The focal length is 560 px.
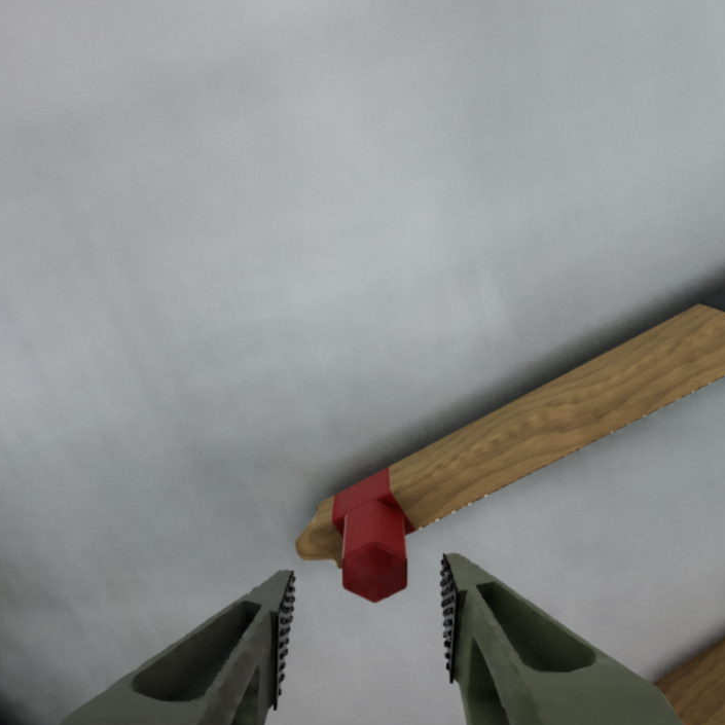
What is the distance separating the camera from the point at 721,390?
0.179m

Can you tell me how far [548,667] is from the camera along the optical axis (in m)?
0.099

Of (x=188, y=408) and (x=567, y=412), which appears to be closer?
(x=567, y=412)

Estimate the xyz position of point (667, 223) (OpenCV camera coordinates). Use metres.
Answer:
(0.090, -0.041, 0.164)

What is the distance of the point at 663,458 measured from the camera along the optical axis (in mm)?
186

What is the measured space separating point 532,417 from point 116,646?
0.175 m

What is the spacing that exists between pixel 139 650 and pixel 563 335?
0.190 metres

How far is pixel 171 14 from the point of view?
0.494ft

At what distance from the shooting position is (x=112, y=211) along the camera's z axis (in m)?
0.165

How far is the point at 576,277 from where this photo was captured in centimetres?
16.9

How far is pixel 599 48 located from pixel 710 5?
0.030m

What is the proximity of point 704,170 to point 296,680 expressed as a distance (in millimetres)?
222

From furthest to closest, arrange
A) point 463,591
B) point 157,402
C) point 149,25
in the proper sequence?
point 157,402
point 149,25
point 463,591

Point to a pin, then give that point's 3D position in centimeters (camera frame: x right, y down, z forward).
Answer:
[377, 568], at (0.4, 5.3, 14.5)

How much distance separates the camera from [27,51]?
153mm

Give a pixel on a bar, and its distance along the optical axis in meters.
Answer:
(558,419), 0.156 meters

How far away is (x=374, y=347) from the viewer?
0.578ft

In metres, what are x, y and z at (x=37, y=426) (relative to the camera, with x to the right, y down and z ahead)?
(-0.107, 0.021, 0.185)

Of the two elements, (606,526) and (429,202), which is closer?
(429,202)
